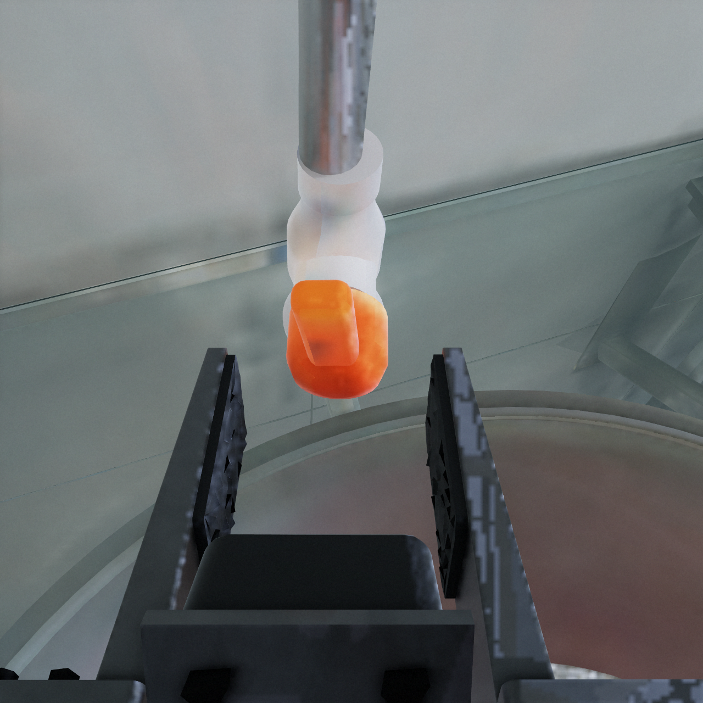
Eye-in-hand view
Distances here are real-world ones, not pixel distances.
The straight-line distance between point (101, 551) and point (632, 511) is 0.202 metres.
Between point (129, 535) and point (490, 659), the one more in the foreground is point (490, 659).
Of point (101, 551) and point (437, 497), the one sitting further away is point (101, 551).
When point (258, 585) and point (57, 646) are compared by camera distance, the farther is point (57, 646).
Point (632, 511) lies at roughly 0.296 metres from the camera.
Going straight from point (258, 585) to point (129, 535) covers 0.195 metres.
